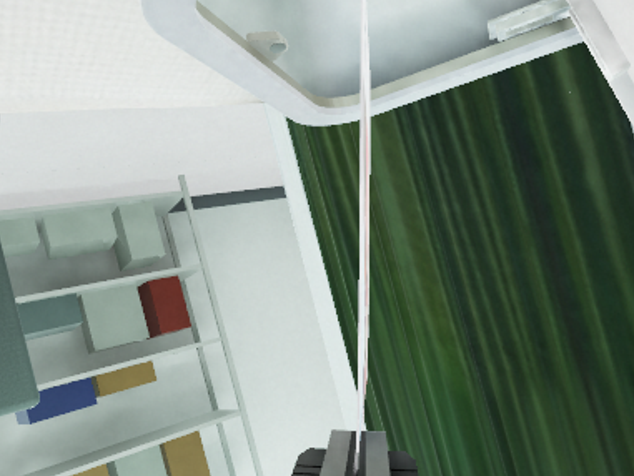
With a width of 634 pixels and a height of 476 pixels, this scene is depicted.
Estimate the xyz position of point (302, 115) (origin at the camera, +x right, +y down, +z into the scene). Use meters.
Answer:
(-0.005, -0.046, 0.231)

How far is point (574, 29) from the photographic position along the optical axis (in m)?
0.217

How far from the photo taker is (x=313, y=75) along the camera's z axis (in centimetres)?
25.1

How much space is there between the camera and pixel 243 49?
0.174 meters

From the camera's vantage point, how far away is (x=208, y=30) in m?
0.155

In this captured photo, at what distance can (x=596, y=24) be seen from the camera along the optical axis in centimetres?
20.5

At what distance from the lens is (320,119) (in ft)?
0.788

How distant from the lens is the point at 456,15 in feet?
0.788

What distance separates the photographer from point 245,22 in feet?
0.683

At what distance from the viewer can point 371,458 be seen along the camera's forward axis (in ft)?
0.410
